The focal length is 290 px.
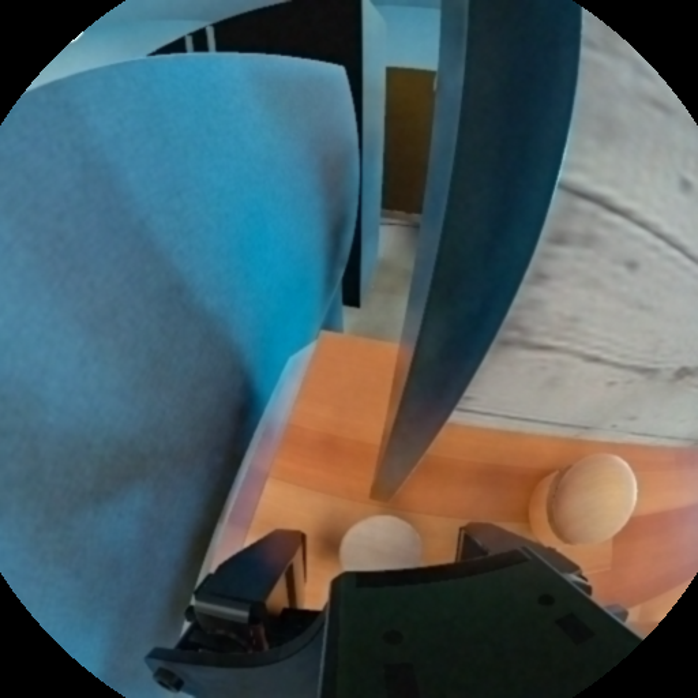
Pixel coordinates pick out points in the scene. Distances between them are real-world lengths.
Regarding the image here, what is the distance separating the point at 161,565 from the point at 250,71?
1.191 feet

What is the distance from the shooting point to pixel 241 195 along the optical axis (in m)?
0.172

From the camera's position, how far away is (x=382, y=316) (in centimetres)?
93.2

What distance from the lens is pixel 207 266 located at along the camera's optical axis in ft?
0.510

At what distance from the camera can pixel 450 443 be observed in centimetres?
13.1

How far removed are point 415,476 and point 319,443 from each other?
0.159ft

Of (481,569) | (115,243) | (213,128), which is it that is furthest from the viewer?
(213,128)

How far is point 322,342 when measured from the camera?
172 mm

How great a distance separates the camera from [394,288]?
1.022m

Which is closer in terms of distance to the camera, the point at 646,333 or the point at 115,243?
the point at 646,333

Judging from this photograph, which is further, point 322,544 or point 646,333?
point 322,544

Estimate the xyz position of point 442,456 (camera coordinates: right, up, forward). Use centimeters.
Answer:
(4.5, -5.2, 12.7)

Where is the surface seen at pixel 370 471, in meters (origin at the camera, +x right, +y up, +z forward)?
(0.010, -0.057, 0.124)

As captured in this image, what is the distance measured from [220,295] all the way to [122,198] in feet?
0.305

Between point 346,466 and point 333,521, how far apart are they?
0.027 meters

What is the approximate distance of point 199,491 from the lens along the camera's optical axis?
17.2cm

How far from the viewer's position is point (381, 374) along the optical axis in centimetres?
15.7
